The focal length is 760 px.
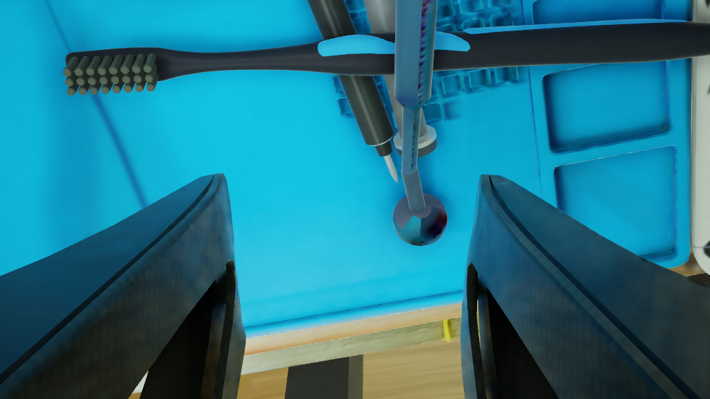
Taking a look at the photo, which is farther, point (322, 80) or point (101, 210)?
point (101, 210)

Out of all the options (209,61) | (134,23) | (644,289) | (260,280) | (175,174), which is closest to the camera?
(644,289)

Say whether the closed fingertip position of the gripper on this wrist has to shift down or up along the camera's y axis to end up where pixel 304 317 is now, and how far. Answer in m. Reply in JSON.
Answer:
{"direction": "down", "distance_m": 0.043}

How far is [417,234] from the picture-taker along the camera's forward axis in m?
0.25

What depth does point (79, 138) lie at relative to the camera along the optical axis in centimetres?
25.6

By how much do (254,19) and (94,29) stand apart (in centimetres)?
5.0

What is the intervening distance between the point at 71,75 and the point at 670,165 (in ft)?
0.64

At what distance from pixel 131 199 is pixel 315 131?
0.236 ft

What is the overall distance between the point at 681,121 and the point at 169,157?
0.561 ft

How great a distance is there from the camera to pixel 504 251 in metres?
0.07

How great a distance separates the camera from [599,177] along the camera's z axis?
26.4 cm

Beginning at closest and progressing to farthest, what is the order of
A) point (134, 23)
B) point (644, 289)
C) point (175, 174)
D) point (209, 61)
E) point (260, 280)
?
1. point (644, 289)
2. point (209, 61)
3. point (134, 23)
4. point (175, 174)
5. point (260, 280)

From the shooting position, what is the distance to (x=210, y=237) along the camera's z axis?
0.272ft

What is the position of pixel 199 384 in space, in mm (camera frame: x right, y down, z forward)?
(-18, 21, 86)

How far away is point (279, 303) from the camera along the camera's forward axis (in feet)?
0.96

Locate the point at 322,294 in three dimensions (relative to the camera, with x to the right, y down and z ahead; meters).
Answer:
(-0.013, 0.037, 0.291)

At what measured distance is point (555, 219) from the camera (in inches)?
3.06

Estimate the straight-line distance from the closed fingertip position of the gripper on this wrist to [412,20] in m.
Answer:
0.11

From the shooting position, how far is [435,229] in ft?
0.83

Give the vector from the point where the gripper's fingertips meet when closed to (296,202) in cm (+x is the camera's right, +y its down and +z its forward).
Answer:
(-2.0, -0.2, 16.9)

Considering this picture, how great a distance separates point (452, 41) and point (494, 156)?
0.178 ft

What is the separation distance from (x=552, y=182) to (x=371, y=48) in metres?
0.09

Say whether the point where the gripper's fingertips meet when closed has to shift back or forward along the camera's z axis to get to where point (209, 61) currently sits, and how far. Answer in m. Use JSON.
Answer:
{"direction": "forward", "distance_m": 0.115}

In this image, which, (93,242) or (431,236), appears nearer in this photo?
(93,242)

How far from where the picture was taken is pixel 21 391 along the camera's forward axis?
0.04 metres

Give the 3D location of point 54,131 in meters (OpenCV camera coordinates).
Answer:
(-0.101, -0.023, 0.255)

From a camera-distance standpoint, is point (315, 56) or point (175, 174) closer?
point (315, 56)
